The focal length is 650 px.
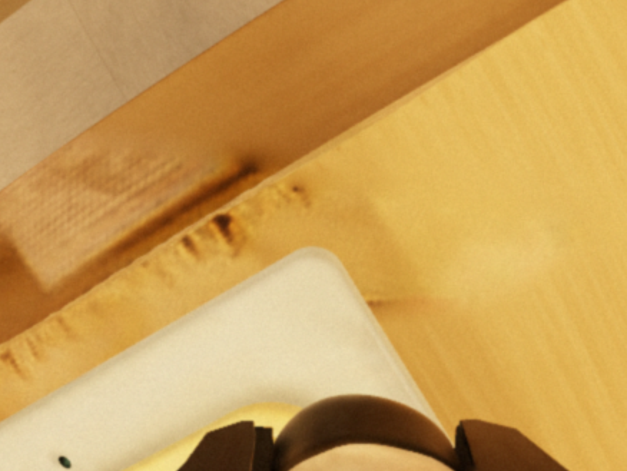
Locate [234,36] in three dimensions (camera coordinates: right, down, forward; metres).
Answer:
(-0.030, -0.074, 0.234)

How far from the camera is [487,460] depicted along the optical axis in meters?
0.09

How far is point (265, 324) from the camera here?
15.1 centimetres

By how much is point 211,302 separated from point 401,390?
5.1cm

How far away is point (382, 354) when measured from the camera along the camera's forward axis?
0.15m

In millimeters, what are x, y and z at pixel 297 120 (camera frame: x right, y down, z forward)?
(-6, -42, 238)

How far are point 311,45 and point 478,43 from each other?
6.3cm

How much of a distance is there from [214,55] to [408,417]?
0.17 m

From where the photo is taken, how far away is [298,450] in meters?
0.10

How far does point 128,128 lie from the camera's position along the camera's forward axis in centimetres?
23.9

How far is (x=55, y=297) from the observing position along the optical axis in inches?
9.81

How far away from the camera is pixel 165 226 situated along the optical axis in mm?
245

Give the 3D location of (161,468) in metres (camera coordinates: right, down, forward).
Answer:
(-0.037, 0.057, 0.150)

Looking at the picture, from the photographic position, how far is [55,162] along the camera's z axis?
0.24 meters

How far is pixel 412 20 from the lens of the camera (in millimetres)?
232
